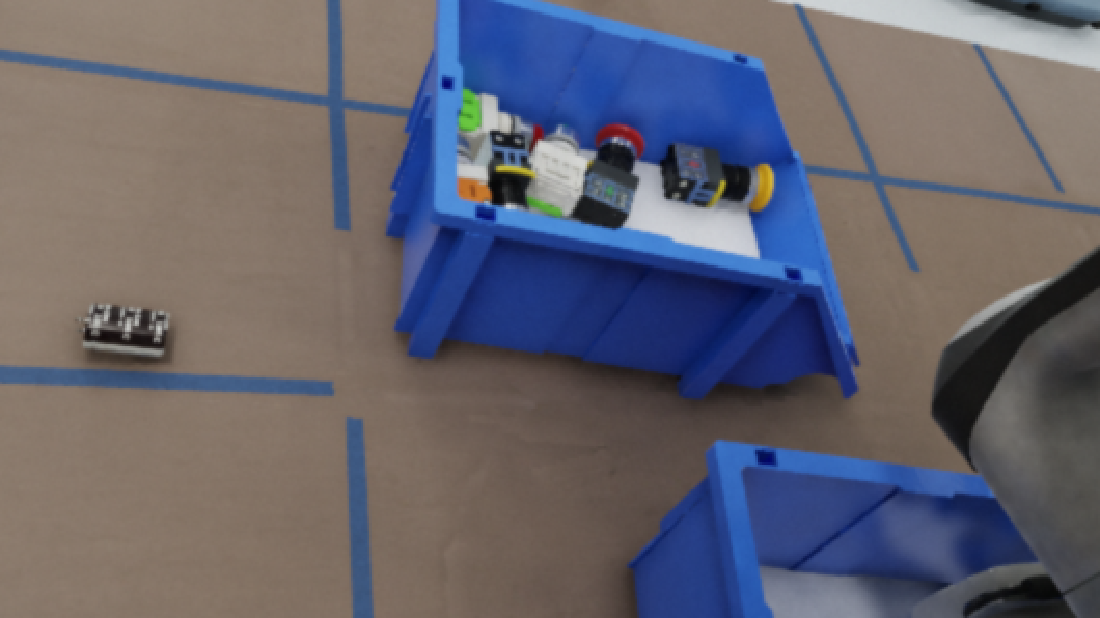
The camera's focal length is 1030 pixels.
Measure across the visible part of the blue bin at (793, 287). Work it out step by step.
Physical size ≈ 22.7 cm
Edge pixels: (612, 364), (663, 33)
Size in pixels = √((663 − 612)² + (364 − 33)²) = 335 px
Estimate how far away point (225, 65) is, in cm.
74.6
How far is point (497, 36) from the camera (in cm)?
69.1
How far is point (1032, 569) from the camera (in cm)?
50.6
